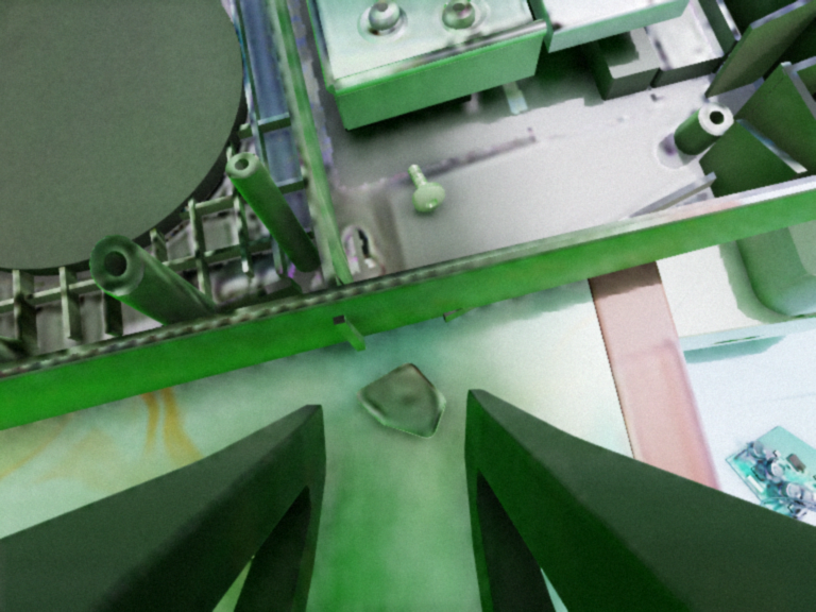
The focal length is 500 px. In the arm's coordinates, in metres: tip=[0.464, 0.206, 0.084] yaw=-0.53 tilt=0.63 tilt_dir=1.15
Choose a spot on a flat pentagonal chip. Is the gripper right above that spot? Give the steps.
Flat pentagonal chip: at (406, 403)
Where the gripper would land: (402, 429)
Gap right in the image ≈ 0.001 m
Gap up in the image ≈ 0.006 m
Image right, in the arm's axes = (cos(yaw), sin(yaw)) = (cos(-0.53), sin(-0.53)) = (0.863, -0.506)
Image up, in the arm's axes = (-sin(yaw), cos(yaw)) = (0.506, 0.863)
Move = gap right × image right + gap up × image up = 0.001 × (0.863, -0.506) + 0.006 × (0.506, 0.863) = (0.004, 0.005) m
New position = tip + move = (0.464, 0.206) + (0.004, 0.005) = (0.468, 0.211) m
Length of the move = √(0.004² + 0.005²) = 0.006 m
Lined up (within 0.02 m)? 0.006 < 0.02, so yes
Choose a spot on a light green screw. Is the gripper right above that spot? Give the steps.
Light green screw: at (424, 202)
Where the gripper would land: (402, 429)
Gap right in the image ≈ 0.005 m
Gap up in the image ≈ 0.051 m
Image right, in the arm's axes = (cos(yaw), sin(yaw)) = (cos(-0.53), sin(-0.53)) = (0.863, -0.506)
Image up, in the arm's axes = (-sin(yaw), cos(yaw)) = (0.506, 0.863)
Move = gap right × image right + gap up × image up = 0.005 × (0.863, -0.506) + 0.051 × (0.506, 0.863) = (0.030, 0.041) m
New position = tip + move = (0.464, 0.206) + (0.030, 0.041) = (0.494, 0.247) m
Length of the move = √(0.030² + 0.041²) = 0.051 m
Lined up (within 0.02 m)? 0.051 ≥ 0.02, so no
